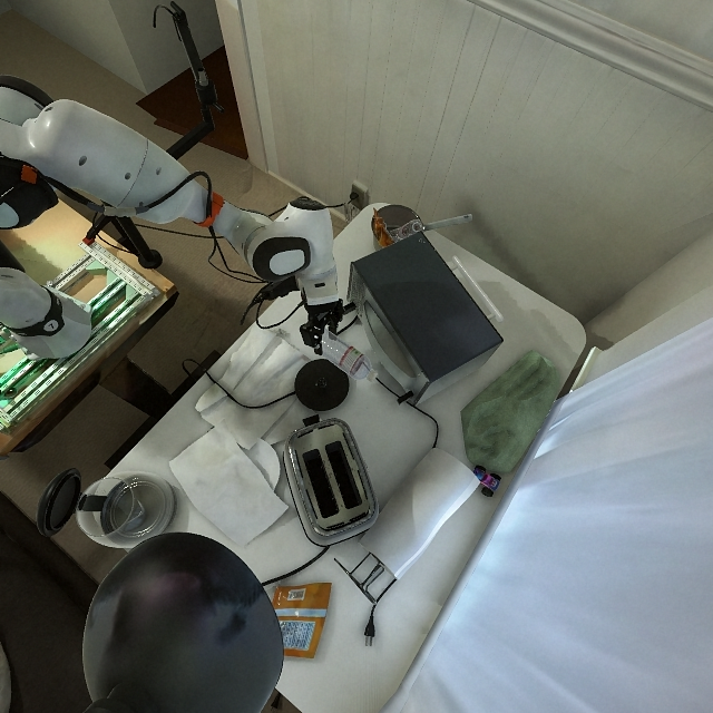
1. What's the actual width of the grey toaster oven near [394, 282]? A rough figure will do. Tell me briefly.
Something like 30 cm.
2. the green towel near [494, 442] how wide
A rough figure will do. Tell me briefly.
Best guess: 17 cm.
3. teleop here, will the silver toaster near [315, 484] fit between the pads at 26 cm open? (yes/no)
yes
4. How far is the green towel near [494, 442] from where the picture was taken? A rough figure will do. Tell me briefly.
The camera is 103 cm from the green towel near [494, 442].
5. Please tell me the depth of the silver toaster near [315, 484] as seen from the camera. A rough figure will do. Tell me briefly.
I'd say 91 cm.
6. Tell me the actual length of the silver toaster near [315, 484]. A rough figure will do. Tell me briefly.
26 cm or so.
